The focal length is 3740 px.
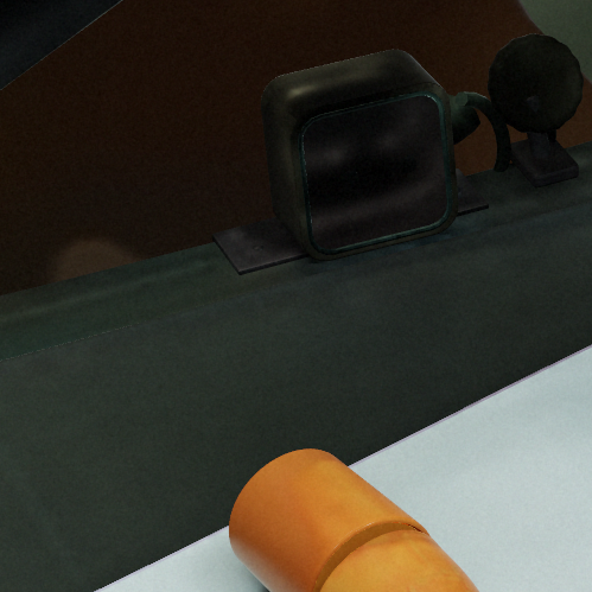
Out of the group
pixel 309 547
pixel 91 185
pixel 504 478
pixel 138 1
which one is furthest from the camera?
pixel 138 1

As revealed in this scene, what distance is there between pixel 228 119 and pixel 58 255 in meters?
0.106

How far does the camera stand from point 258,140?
1433 mm

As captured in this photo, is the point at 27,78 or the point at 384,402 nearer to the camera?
the point at 384,402

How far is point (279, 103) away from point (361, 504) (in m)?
0.187

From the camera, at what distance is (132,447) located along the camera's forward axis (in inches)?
39.89

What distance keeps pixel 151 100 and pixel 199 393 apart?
43.7 cm

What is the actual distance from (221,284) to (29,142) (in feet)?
1.220

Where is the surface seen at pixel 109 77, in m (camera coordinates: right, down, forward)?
(-0.073, -0.086, 1.470)

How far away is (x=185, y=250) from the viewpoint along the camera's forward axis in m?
1.090

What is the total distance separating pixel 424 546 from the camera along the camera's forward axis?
2.982 ft

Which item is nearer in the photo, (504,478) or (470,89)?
(504,478)

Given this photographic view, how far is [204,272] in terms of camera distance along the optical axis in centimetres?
108.1

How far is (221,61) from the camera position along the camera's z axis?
4.848 feet

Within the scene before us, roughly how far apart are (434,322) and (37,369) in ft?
0.371

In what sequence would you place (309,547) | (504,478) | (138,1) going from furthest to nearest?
(138,1) → (504,478) → (309,547)

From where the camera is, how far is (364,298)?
106.6cm

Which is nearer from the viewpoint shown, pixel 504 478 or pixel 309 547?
pixel 309 547

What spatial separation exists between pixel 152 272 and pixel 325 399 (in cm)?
8.1

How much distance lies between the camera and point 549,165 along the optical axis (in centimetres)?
111.3

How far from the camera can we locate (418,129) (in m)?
1.075

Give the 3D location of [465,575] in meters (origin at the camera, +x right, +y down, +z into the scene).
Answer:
(0.041, 0.068, 0.907)

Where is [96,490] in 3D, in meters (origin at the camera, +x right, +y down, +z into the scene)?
(-0.053, 0.052, 0.999)
